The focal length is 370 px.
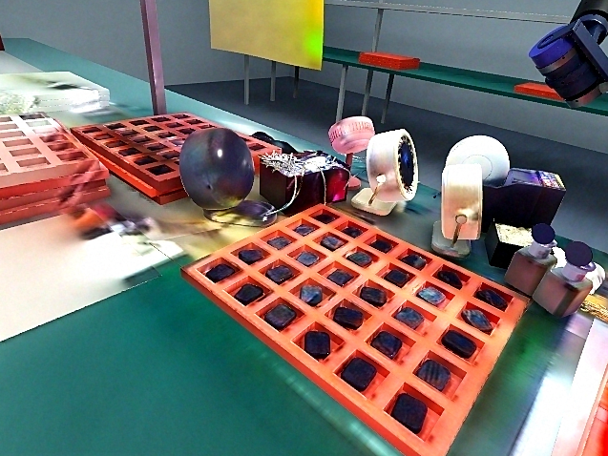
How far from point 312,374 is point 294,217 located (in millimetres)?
380

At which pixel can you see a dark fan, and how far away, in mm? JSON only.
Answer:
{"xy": [215, 172], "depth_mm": 683}

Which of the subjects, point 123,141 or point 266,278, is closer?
point 266,278

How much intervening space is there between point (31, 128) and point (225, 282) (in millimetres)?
726

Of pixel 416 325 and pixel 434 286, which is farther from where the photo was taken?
pixel 434 286

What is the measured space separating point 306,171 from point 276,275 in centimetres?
29.9

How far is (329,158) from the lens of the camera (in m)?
0.905

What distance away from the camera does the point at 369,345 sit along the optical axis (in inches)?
19.26

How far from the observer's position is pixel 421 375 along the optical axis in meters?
0.459

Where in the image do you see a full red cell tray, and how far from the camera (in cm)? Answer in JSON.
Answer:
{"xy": [405, 364], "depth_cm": 46.7}

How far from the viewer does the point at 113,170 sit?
0.892 metres

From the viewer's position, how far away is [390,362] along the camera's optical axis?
469 millimetres

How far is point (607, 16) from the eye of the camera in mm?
749

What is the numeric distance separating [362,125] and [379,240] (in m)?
0.307

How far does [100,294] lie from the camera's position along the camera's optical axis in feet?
1.829

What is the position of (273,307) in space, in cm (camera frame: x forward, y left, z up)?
(55.5, 4.5, -11.8)

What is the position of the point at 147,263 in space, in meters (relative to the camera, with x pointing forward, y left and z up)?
(0.629, 0.263, -0.060)

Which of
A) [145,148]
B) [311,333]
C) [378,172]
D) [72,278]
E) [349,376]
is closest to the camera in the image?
[349,376]

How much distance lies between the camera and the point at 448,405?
1.384 ft

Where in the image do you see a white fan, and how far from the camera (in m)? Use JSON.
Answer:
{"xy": [445, 241], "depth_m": 0.746}
